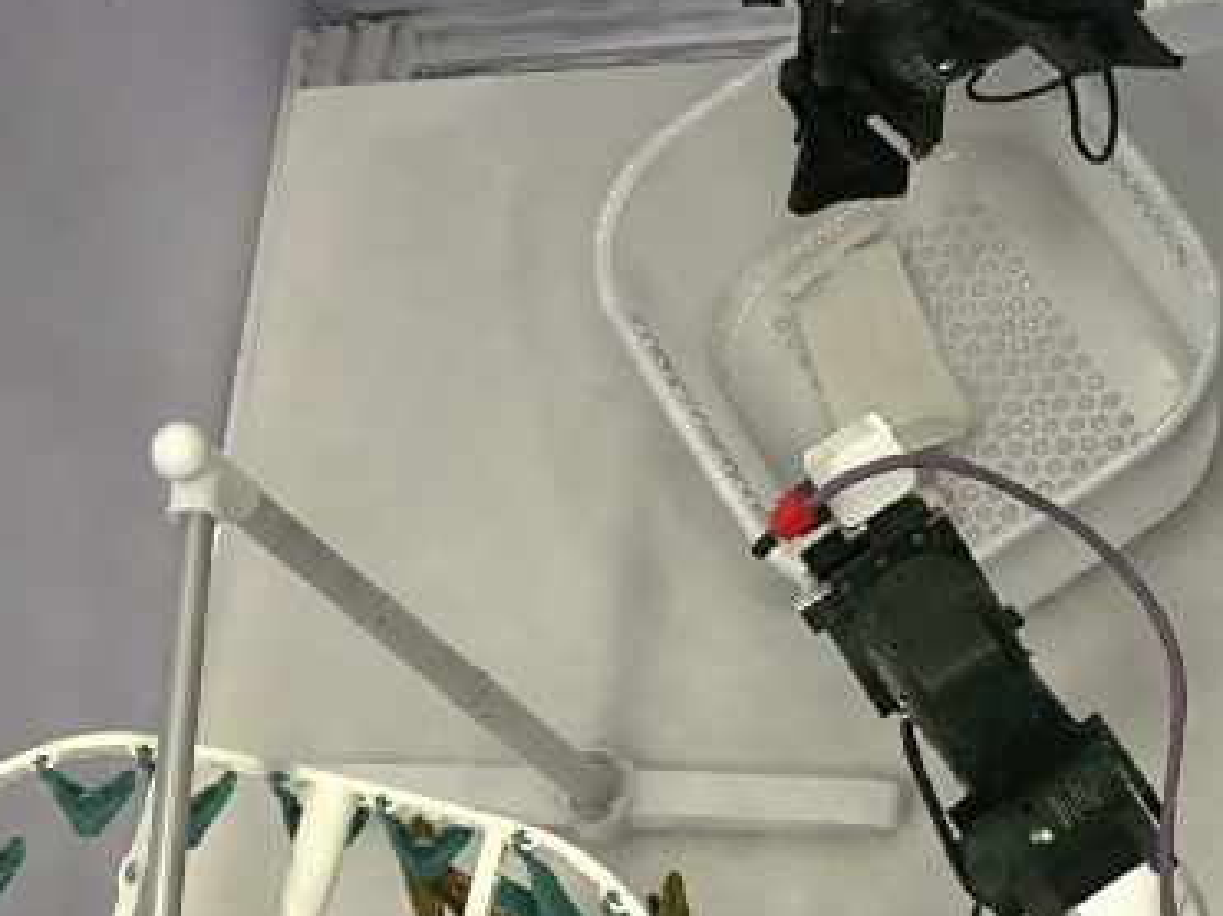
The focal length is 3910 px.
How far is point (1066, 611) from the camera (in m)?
2.23
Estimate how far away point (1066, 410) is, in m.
2.27
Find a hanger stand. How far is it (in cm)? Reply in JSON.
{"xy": [782, 805], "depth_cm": 222.8}
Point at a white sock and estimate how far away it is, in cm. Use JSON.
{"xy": [832, 301], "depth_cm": 234.6}
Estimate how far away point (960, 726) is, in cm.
166.8
